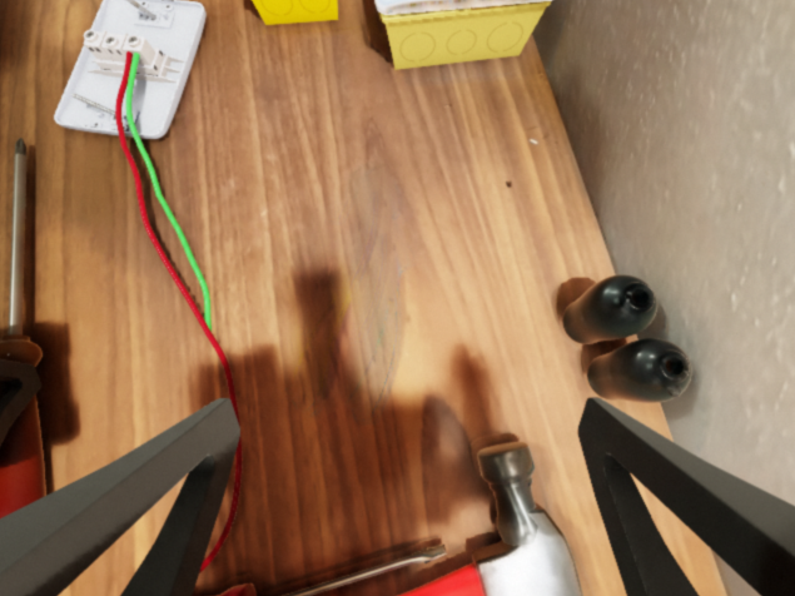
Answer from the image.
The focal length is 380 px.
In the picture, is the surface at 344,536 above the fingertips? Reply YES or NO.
NO.

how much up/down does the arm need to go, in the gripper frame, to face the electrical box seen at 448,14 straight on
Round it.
12 cm up.

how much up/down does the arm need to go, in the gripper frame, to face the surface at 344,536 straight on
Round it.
14 cm down.

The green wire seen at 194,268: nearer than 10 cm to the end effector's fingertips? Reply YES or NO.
NO.

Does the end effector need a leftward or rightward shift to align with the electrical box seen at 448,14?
Right.

